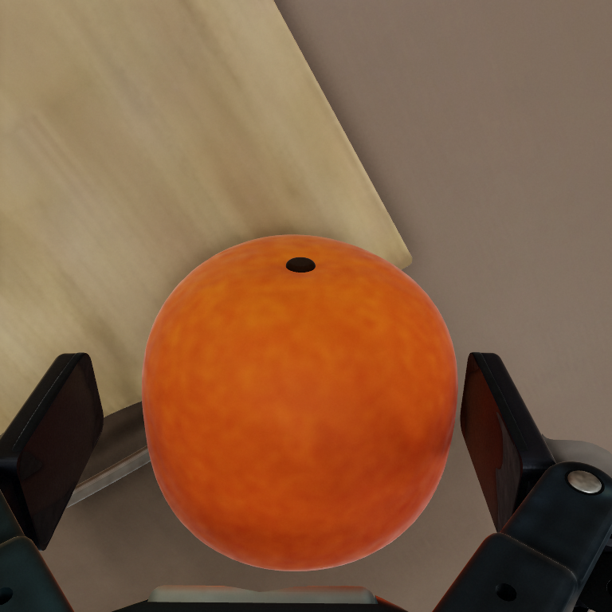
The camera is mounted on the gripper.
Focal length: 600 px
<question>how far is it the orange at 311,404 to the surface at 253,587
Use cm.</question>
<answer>17.7</answer>
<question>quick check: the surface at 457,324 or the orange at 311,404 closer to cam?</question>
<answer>orange at 311,404</answer>
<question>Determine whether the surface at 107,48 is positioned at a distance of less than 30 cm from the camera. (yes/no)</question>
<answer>Yes.</answer>
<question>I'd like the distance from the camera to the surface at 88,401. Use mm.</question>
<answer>134</answer>
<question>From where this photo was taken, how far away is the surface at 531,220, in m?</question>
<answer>0.191</answer>
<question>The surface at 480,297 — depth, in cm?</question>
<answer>20.1</answer>
